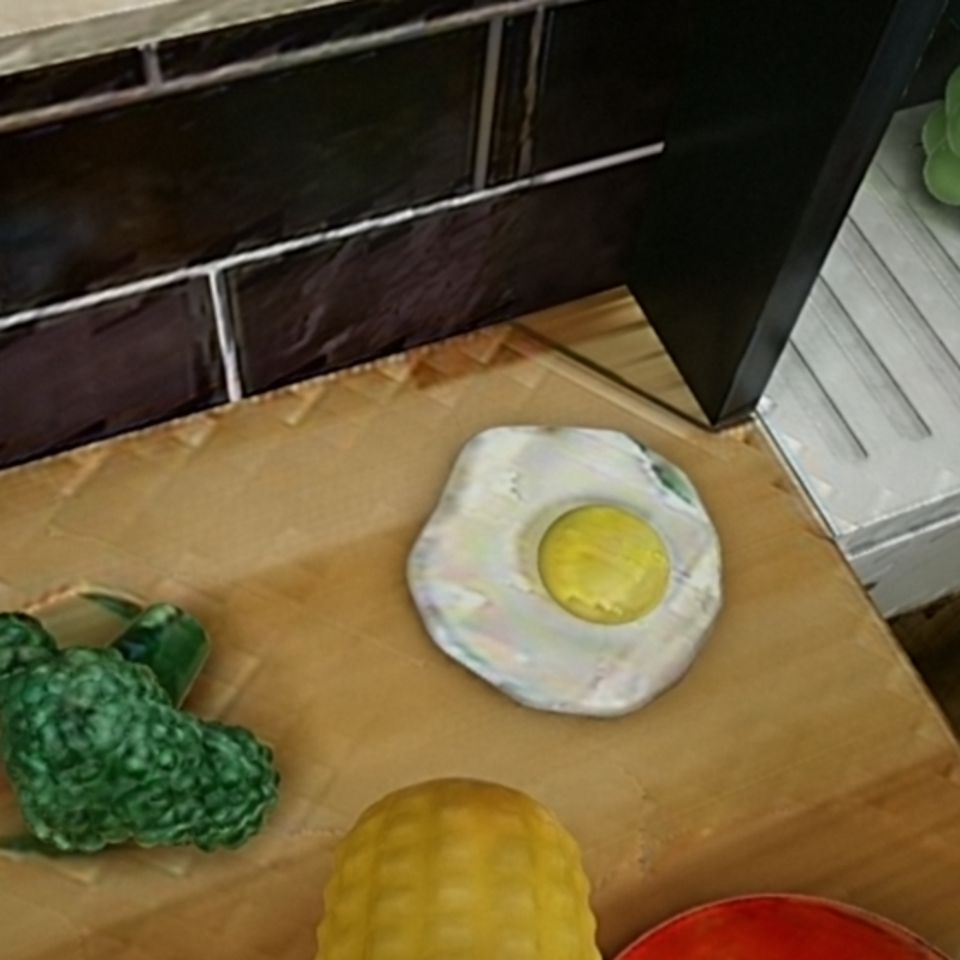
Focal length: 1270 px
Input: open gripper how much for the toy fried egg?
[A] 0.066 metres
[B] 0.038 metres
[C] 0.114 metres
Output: [A] 0.066 metres
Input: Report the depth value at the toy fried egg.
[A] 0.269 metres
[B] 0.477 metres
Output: [A] 0.269 metres
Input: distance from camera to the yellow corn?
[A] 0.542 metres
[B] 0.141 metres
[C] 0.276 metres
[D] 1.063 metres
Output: [B] 0.141 metres
